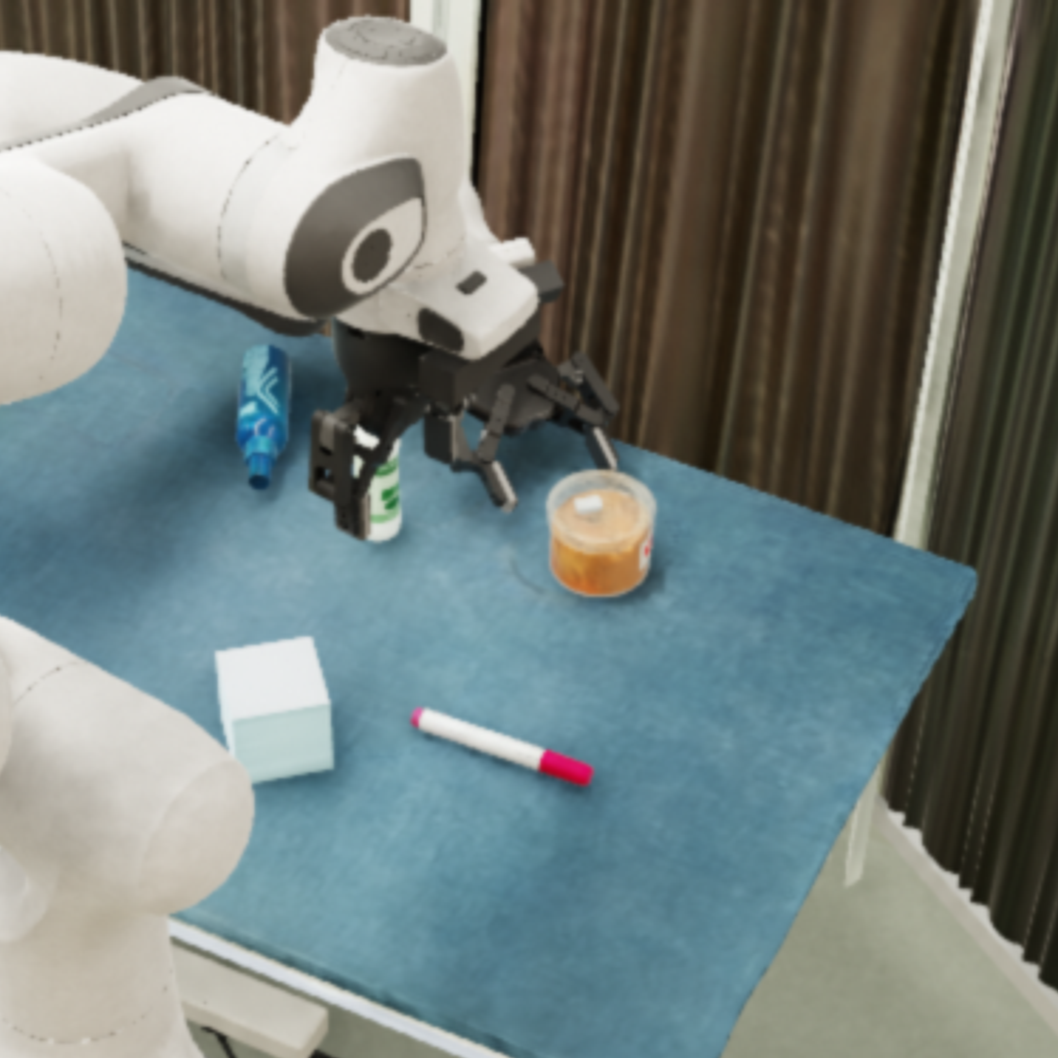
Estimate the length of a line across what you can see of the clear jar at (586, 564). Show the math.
Real size ~ 7.7 cm
Opposite edges: (549, 563), (647, 568)
Apparent size = sqrt((647 - 549)**2 + (568 - 563)**2) = 98 px
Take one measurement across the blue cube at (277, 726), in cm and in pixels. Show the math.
Real size ~ 9.7 cm
Opposite edges: (264, 645), (286, 777)
Apparent size = sqrt((286 - 264)**2 + (777 - 645)**2) = 134 px
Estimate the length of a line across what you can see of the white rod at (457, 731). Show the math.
Real size ~ 10.1 cm
Opposite edges: (413, 716), (540, 759)
Apparent size = sqrt((540 - 413)**2 + (759 - 716)**2) = 134 px
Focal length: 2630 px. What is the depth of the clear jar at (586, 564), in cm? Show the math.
Depth = focal length * real size / apparent size = 2630 * 7.7 / 98 = 206.6 cm
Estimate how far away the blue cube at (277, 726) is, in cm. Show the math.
Depth = focal length * real size / apparent size = 2630 * 9.7 / 134 = 190.4 cm
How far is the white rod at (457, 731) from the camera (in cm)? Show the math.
Depth = focal length * real size / apparent size = 2630 * 10.1 / 134 = 198.2 cm
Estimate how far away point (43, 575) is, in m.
2.04
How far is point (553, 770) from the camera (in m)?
1.91
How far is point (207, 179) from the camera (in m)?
1.43
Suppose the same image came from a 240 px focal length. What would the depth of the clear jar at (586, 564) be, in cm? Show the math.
Depth = focal length * real size / apparent size = 240 * 7.7 / 98 = 18.9 cm
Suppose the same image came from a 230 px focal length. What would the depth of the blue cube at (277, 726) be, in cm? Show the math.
Depth = focal length * real size / apparent size = 230 * 9.7 / 134 = 16.6 cm
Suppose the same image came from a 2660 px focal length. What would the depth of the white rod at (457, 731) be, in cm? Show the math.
Depth = focal length * real size / apparent size = 2660 * 10.1 / 134 = 200.5 cm
